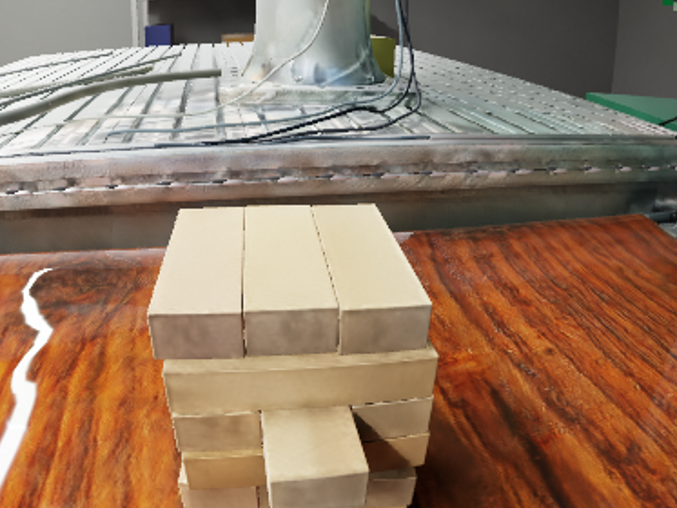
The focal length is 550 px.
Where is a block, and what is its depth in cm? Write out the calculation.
Location: (313, 390)
Edges: (165, 390), (437, 367)
Apparent size = √((437 − 165)² + (390 − 367)²) = 273 px
True size ≈ 7.4 cm
Distance = focal length × true size ÷ apparent size = 550 × 7.4 ÷ 273 = 14.9 cm
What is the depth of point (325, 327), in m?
0.141
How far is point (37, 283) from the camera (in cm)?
34.4
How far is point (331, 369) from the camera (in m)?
0.140
